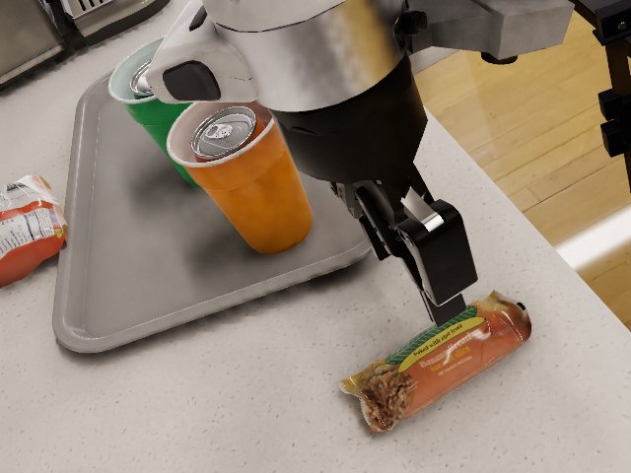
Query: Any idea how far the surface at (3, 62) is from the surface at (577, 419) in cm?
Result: 79.5 centimeters.
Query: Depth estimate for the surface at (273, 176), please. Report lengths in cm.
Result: 69.5 centimeters.
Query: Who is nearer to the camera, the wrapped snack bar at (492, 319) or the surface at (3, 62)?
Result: The wrapped snack bar at (492, 319).
